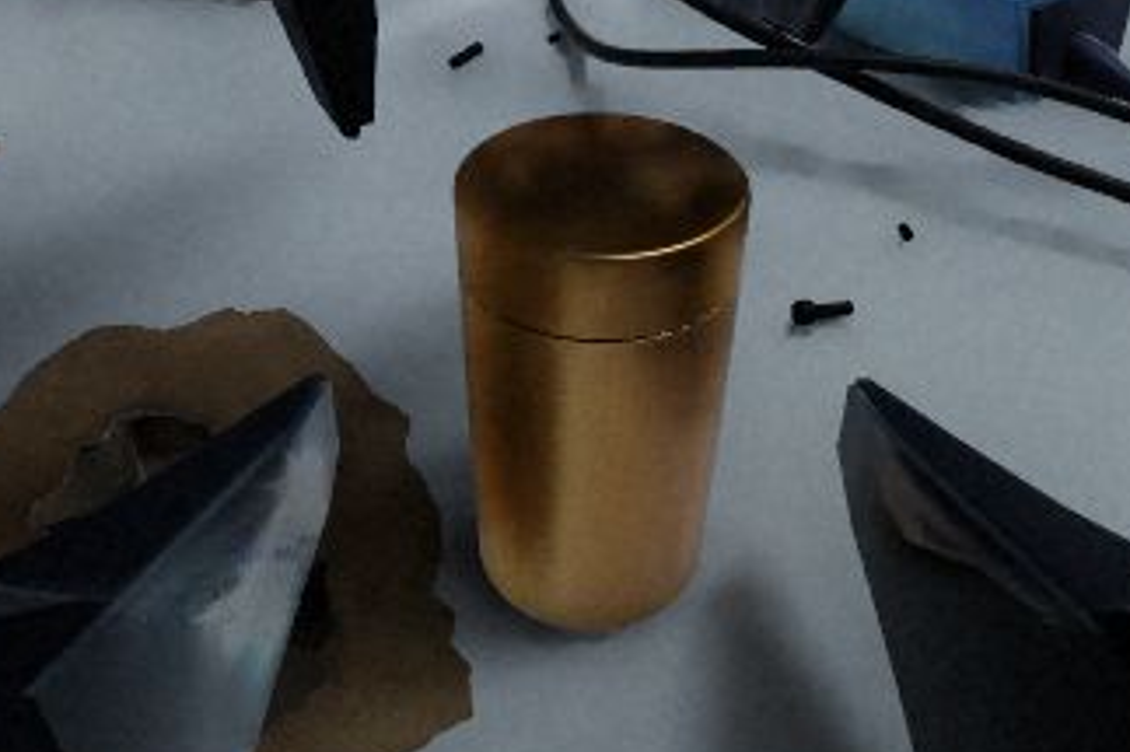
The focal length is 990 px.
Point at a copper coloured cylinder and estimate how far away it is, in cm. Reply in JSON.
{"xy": [603, 421], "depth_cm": 10.7}
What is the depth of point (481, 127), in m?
0.260
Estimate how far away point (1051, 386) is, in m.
0.173
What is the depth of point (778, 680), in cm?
12.4
